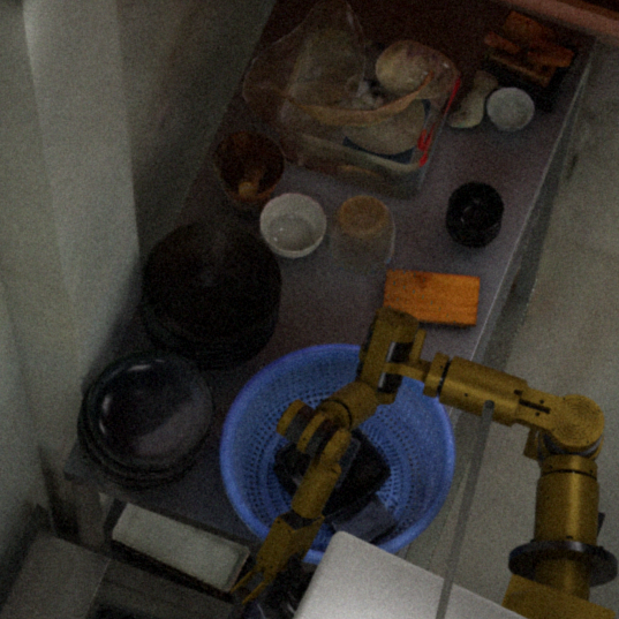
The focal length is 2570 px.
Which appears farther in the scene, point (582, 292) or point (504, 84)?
point (582, 292)

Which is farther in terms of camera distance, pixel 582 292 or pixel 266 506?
pixel 582 292

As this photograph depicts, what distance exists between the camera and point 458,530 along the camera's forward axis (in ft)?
8.475

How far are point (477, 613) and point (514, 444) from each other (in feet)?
9.121

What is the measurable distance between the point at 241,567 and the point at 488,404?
259.1 cm

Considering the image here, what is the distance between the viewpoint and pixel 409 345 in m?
4.187

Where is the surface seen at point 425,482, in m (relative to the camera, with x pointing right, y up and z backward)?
(0.201, -0.298, -4.434)

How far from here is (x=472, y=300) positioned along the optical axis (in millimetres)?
4589

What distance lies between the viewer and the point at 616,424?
582.4 cm

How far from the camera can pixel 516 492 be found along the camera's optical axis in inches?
226.34

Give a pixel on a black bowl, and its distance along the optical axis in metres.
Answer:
[152,390], 4.366 metres

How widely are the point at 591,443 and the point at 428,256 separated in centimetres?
63.6

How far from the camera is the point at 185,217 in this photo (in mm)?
4674

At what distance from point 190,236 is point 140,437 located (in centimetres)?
37.8

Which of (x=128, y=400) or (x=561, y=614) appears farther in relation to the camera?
(x=128, y=400)

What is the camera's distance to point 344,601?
9.924 feet

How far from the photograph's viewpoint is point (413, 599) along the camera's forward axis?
3.031m

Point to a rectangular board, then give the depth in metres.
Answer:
(452,307), 4.582 metres

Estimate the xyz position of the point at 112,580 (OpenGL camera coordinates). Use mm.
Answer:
(-365, -502, -4771)
